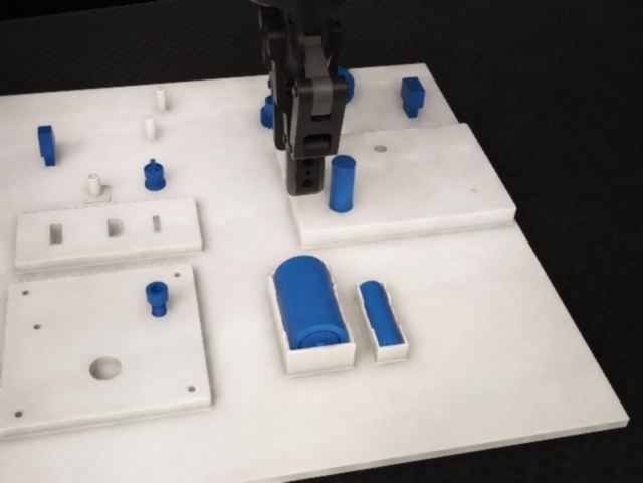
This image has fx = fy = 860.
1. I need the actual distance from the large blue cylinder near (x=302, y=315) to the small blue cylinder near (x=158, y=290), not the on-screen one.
approximately 8.9 cm
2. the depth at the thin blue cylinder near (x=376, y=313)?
approximately 50.4 cm
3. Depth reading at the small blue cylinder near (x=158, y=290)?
approximately 49.9 cm
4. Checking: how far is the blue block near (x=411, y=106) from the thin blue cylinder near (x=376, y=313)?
approximately 22.8 cm
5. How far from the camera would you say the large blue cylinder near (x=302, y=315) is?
approximately 47.7 cm
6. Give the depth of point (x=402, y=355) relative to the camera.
approximately 49.4 cm
